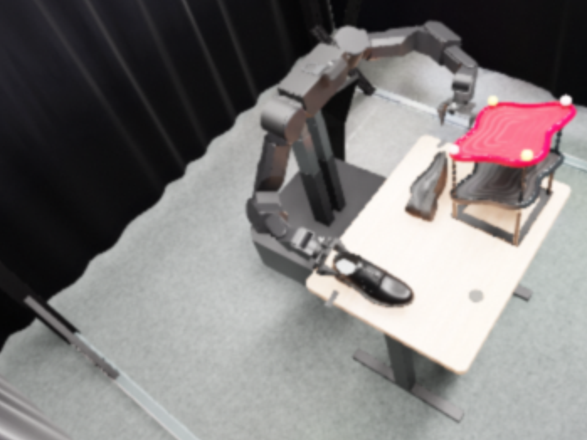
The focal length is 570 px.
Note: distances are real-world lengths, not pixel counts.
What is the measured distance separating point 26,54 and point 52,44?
0.113 meters

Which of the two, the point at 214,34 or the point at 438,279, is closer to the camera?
the point at 438,279

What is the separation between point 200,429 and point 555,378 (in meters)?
1.470

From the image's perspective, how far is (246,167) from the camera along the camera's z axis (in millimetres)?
3342

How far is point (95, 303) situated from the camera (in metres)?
2.990

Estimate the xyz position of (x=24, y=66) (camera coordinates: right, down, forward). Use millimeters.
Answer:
(-1105, -637, 2442)

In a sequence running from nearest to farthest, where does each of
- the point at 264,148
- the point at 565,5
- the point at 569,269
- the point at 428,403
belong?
the point at 264,148, the point at 428,403, the point at 569,269, the point at 565,5

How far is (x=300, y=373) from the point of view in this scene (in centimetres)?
249.6

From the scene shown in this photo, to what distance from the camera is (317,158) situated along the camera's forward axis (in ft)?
7.623

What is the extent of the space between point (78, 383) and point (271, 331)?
3.021 feet

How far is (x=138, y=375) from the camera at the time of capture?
267.9 centimetres

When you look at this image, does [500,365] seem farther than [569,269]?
No

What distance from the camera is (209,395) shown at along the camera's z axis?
2536 mm

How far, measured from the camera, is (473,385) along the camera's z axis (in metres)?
2.286

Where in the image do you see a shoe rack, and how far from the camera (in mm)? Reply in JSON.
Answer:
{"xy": [502, 177], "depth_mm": 1835}

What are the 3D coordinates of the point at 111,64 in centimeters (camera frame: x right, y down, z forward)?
(-83.2, -71.9, 269.6)

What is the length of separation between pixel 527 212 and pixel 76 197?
2.057 metres

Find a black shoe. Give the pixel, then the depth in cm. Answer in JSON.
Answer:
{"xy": [394, 289], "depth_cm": 174.3}

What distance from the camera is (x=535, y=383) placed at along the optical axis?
7.315 feet
